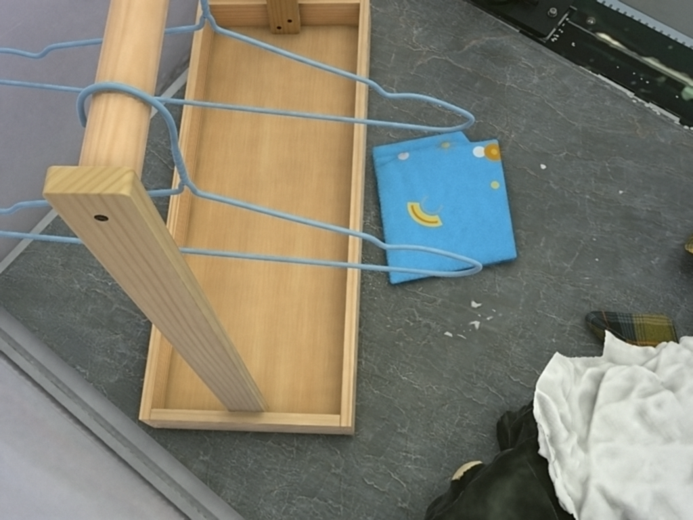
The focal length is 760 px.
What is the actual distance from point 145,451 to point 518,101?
0.643 metres

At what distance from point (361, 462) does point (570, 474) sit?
24.5 centimetres

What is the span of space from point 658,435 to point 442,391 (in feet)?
0.783

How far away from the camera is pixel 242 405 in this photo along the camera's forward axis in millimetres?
789

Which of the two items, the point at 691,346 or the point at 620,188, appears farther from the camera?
the point at 620,188

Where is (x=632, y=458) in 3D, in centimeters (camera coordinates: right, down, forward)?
(26.6, 18.5, 70.8)

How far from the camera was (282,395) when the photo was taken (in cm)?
87.3

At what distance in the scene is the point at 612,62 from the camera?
101.6cm

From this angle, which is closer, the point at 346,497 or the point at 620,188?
the point at 346,497

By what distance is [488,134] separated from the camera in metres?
0.990

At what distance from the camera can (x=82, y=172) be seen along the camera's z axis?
0.335 m

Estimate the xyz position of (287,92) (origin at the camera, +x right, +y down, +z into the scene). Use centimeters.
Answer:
(-8.0, -22.5, 102.4)

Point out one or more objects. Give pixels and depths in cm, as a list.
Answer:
- blue hanger (123, 87): 36.2 cm
- blue folded cloth (458, 203): 93.9 cm

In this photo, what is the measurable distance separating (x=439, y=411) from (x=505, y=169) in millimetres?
321

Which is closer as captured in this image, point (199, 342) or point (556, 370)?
point (199, 342)

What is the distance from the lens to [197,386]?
2.901 ft

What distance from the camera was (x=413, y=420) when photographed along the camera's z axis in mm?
862

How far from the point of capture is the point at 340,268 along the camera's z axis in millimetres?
925
